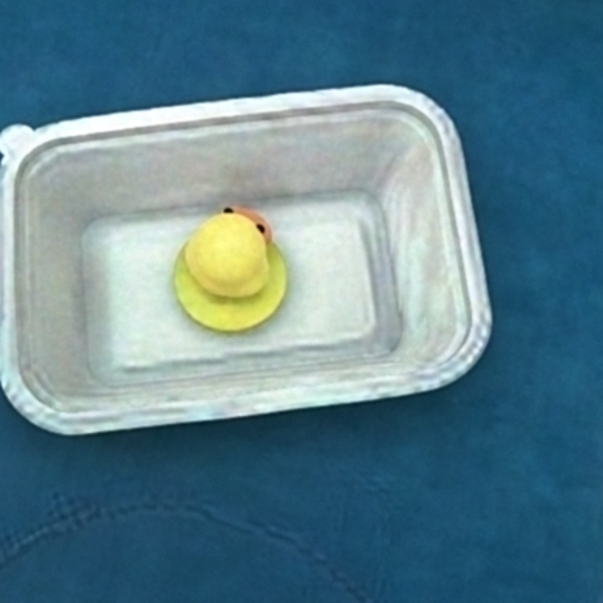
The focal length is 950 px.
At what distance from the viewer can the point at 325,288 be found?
1.361 feet

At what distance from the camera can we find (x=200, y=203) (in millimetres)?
420

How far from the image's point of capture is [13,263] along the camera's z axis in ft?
1.170

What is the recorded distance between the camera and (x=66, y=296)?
391 mm

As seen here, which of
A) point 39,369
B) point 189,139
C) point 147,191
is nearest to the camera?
point 39,369

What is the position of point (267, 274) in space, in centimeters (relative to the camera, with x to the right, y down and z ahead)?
(-1.4, -1.1, 39.5)

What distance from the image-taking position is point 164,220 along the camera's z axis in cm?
42.0

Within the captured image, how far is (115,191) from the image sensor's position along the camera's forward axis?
1.327 feet

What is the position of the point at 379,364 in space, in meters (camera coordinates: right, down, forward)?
(0.031, 0.024, 0.378)

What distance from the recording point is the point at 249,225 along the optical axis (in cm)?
38.0

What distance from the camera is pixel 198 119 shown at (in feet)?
1.238

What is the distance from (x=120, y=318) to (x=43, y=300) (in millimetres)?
43

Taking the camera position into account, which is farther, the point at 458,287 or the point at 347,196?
the point at 347,196

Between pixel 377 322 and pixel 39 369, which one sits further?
pixel 377 322

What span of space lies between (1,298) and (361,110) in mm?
162

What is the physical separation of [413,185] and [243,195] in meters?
0.075

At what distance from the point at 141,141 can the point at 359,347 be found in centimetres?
12.6

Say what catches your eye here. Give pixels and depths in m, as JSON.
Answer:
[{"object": "off-white rectangular open container", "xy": [421, 321], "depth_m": 0.396}, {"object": "yellow chick toy", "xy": [233, 247], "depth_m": 0.373}]
